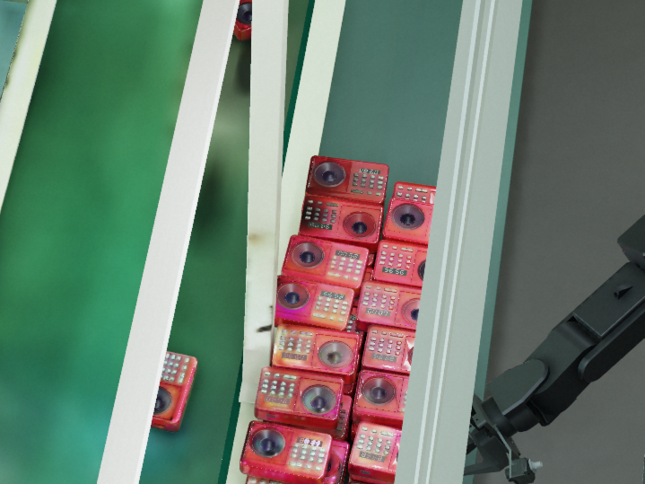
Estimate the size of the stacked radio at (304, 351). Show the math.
Physical size ≈ 11.3 cm
Endpoints: (274, 347), (357, 359)
Size in pixels = √((357 − 274)² + (359 − 347)²) = 84 px
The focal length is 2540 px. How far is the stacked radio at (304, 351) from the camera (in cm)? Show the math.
Depth = focal length × physical size ÷ size in pixels = 2540 × 11.3 ÷ 84 = 341.7 cm
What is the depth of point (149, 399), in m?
2.145
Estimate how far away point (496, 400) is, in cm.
320.0
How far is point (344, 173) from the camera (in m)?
3.608
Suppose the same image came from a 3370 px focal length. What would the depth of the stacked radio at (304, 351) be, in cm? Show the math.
Depth = focal length × physical size ÷ size in pixels = 3370 × 11.3 ÷ 84 = 453.3 cm
